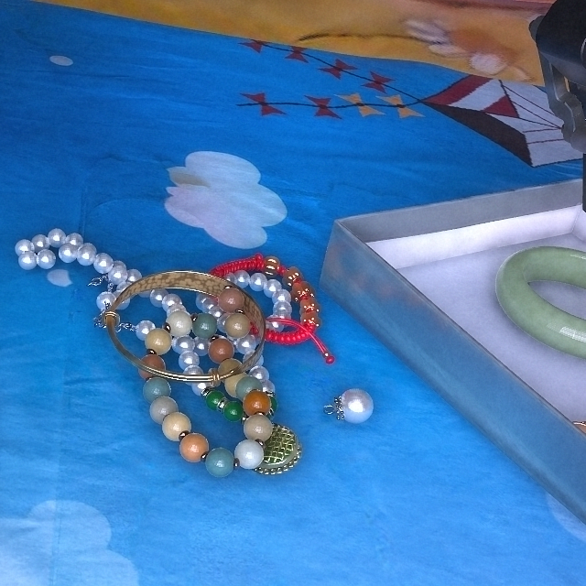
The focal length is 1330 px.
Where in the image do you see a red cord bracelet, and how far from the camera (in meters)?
[272, 265], 0.593 meters

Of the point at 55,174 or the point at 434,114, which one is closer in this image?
the point at 55,174

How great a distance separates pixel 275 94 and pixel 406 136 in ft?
0.263

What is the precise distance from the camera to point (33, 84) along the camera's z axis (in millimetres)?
709

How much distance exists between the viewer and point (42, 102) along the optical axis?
695mm

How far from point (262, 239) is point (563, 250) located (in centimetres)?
14.5

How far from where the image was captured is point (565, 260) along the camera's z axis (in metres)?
0.642

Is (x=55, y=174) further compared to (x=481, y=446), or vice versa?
(x=55, y=174)

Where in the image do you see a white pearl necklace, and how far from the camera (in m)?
[57,239], 0.567 m

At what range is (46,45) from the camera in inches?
29.76

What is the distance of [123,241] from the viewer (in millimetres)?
596

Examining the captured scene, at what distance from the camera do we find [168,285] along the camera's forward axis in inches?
21.35

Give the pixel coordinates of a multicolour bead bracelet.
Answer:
(223, 467)

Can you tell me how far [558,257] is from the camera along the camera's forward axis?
64.0 centimetres

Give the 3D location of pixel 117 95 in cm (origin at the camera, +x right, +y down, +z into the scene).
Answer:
(-9.5, -10.7, 72.1)

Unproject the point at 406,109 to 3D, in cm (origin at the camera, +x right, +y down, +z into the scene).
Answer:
(6.8, -11.0, 79.6)

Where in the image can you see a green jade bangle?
[569, 327]

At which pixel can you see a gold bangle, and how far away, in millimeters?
(160,281), 540 millimeters

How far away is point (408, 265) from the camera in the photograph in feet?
2.069

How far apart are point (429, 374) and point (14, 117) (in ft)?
0.862

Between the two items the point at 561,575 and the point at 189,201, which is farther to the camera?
the point at 189,201

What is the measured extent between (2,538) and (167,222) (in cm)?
22.8

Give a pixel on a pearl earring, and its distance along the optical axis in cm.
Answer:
(361,408), 51.1 cm
